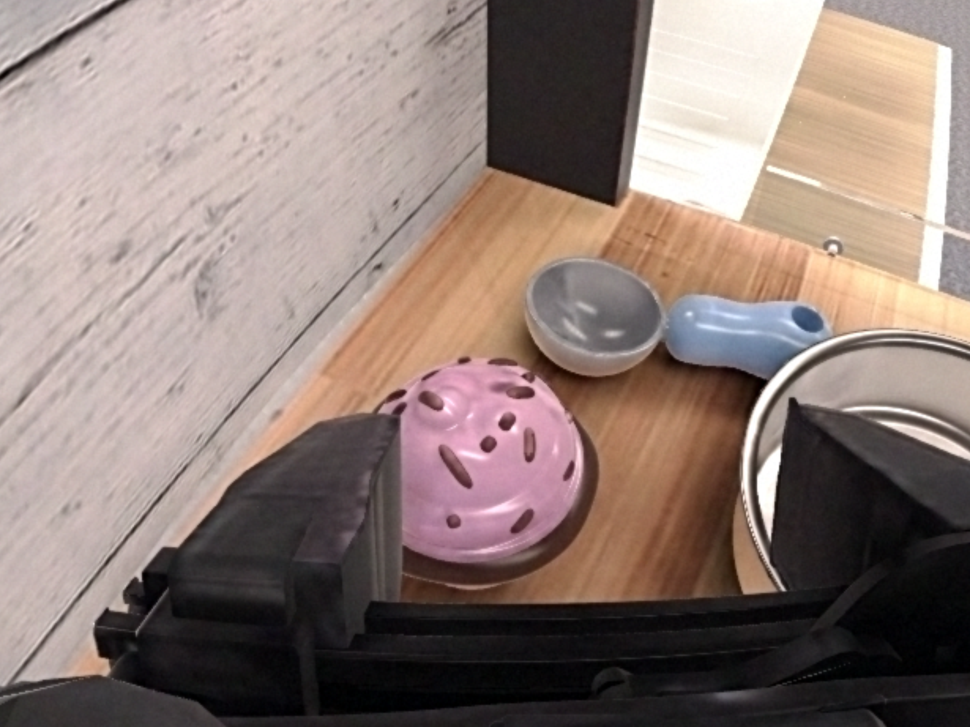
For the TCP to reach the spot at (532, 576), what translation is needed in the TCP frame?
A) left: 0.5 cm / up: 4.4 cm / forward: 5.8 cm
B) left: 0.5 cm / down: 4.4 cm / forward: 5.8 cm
B)
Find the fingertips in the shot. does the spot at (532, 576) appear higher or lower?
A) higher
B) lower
B)
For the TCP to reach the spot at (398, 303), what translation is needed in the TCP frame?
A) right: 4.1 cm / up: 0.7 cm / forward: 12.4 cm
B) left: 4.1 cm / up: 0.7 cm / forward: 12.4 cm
B)
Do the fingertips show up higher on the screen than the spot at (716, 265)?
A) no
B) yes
A)
